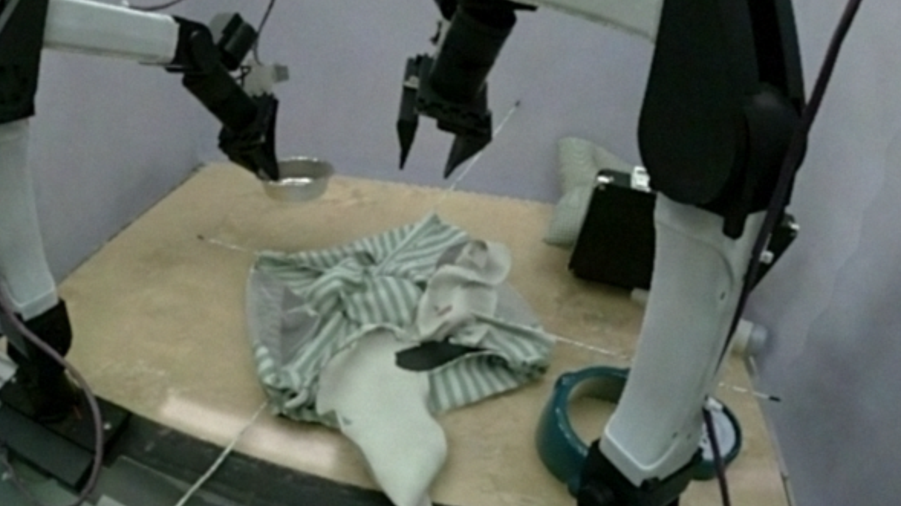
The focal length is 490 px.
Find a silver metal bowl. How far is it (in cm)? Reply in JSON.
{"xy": [294, 181], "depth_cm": 75.8}
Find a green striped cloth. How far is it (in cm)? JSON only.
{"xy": [372, 312], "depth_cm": 62.4}
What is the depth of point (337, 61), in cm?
99.3
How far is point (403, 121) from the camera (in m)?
0.499
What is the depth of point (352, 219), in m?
0.923
